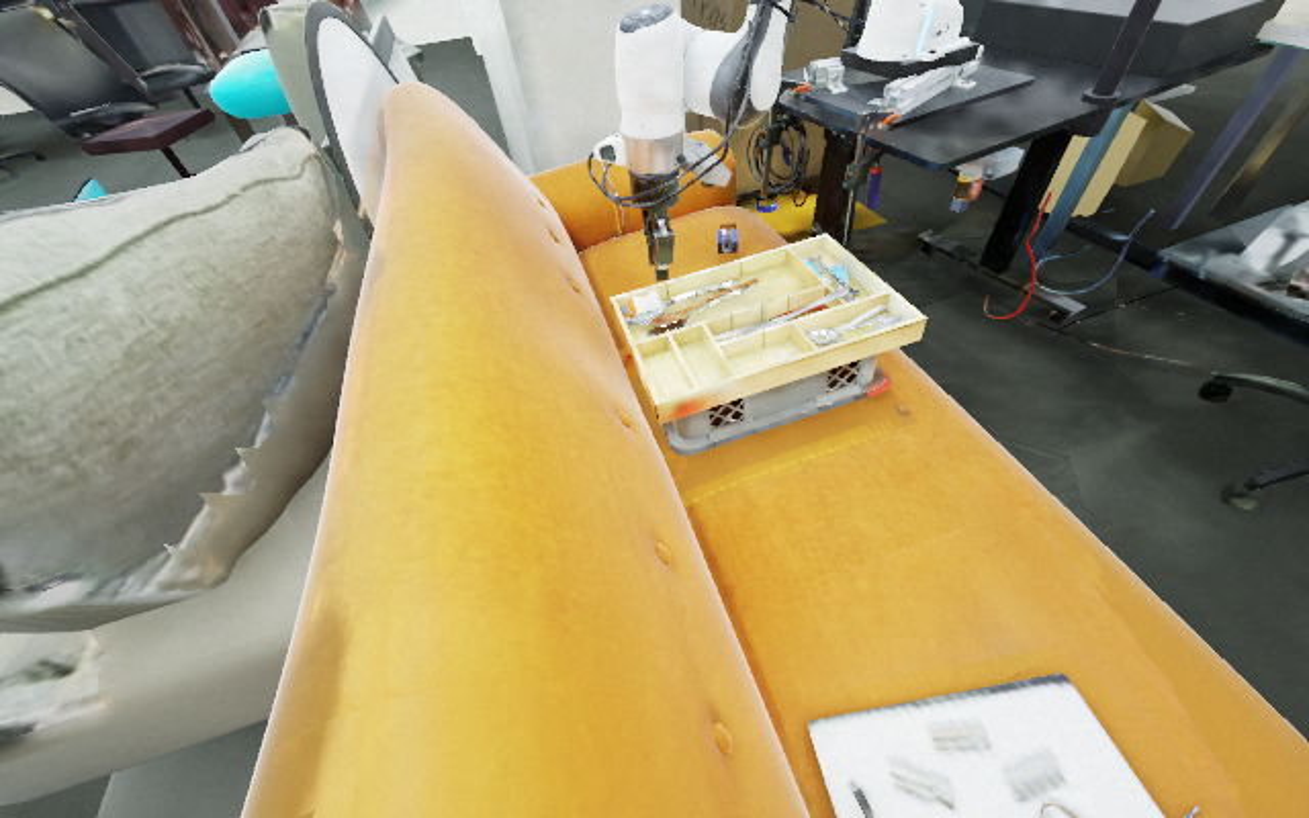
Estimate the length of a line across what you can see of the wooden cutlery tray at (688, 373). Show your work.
Actual size ≈ 45.3 cm
Edges: (641, 380), (899, 295)
Apparent size = √((899 - 641)² + (380 - 295)²) = 272 px
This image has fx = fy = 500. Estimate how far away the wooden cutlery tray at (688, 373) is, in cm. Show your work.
Depth = focal length · actual size / apparent size = 500 · 45.3 / 272 = 83.3 cm
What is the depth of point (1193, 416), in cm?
133.7
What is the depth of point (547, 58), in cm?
128.8
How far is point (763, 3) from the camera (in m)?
0.590
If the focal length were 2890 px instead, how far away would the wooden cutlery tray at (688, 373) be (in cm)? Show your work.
Depth = focal length · actual size / apparent size = 2890 · 45.3 / 272 = 481.3 cm
